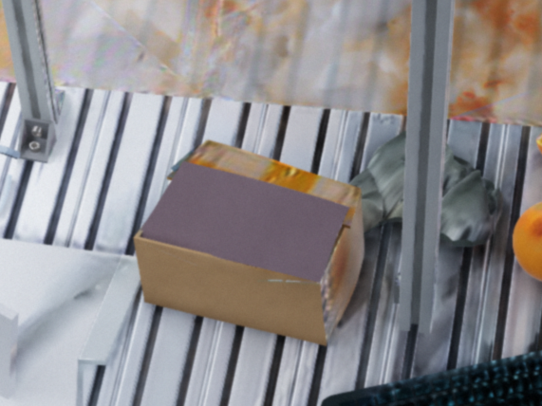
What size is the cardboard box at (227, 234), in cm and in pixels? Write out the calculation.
True size ≈ 20.7 cm
Edge pixels: (151, 213), (359, 271)
Size in the image = √((359 - 151)² + (271 - 213)²) = 216 px
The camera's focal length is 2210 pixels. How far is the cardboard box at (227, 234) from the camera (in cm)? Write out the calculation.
Distance = focal length × true size / size in the image = 2210 × 20.7 / 216 = 211.8 cm
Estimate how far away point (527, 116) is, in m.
2.194
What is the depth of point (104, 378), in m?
2.034
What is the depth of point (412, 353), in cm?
205.4
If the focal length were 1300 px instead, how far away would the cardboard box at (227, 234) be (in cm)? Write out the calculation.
Distance = focal length × true size / size in the image = 1300 × 20.7 / 216 = 124.6 cm
